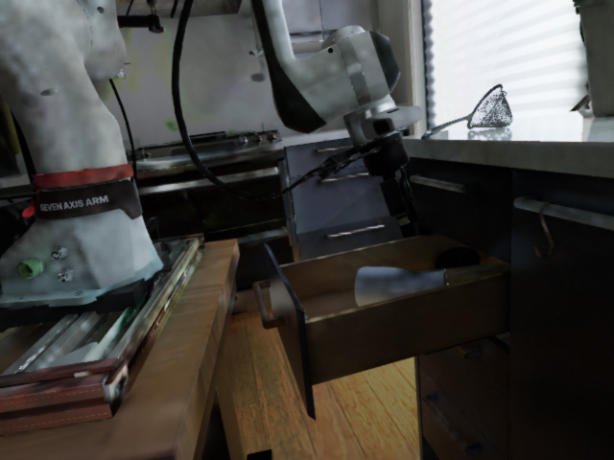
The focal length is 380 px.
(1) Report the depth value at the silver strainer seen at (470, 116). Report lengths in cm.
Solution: 75.0cm.
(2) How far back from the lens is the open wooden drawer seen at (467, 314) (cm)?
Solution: 62.0cm.
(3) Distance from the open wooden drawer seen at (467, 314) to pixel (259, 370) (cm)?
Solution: 117.4cm.
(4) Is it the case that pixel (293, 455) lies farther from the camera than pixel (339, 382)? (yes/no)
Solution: No.
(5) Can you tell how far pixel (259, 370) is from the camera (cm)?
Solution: 159.9cm.
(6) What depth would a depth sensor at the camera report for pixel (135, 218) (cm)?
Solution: 53.2cm.
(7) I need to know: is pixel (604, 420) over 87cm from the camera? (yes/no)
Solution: No.
